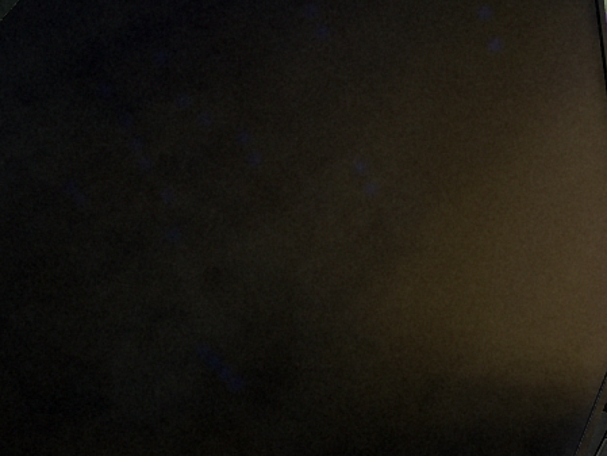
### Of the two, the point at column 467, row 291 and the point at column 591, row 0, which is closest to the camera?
Pretty sure it's the point at column 467, row 291.

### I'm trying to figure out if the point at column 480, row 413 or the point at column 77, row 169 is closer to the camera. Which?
The point at column 77, row 169 is closer.

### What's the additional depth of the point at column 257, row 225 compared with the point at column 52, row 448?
by 55mm

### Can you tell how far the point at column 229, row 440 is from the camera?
Around 319mm.

